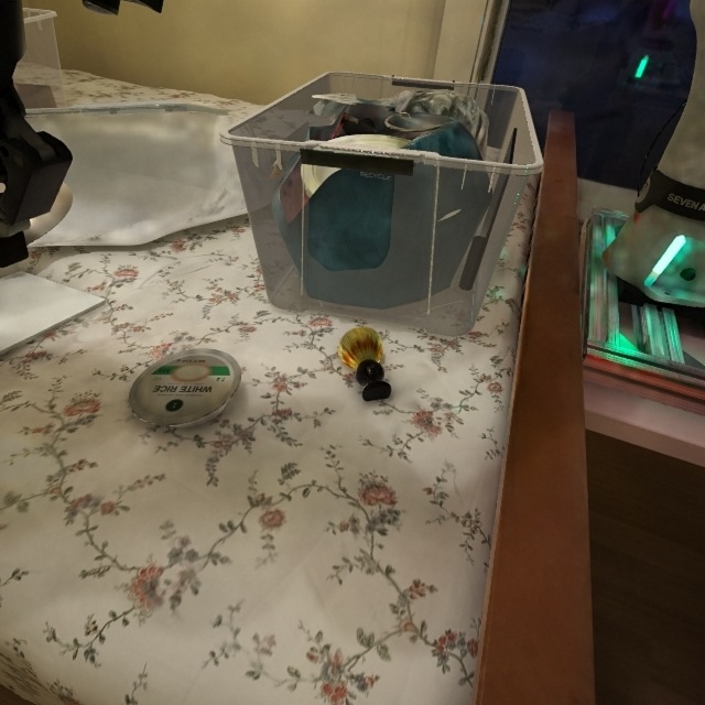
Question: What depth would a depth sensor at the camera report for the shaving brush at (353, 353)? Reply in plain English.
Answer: That's 61.5 cm.

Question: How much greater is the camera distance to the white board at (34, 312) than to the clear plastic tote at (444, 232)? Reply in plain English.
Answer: About 10.9 cm further away.

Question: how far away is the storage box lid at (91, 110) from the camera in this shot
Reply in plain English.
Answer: About 65.9 cm.

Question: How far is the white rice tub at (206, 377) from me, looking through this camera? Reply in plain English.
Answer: 54.8 cm.

